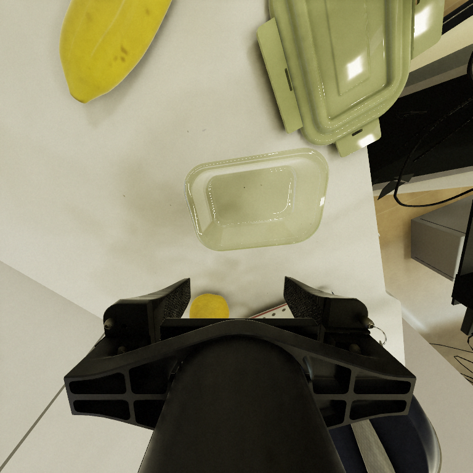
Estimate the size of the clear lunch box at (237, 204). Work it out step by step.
Real size ≈ 13.7 cm
Opposite edges: (189, 212), (327, 191)
Size in the image = √((327 − 189)² + (212 − 191)²) = 140 px
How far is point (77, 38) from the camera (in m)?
0.099
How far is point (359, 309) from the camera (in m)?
0.080
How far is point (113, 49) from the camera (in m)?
0.107
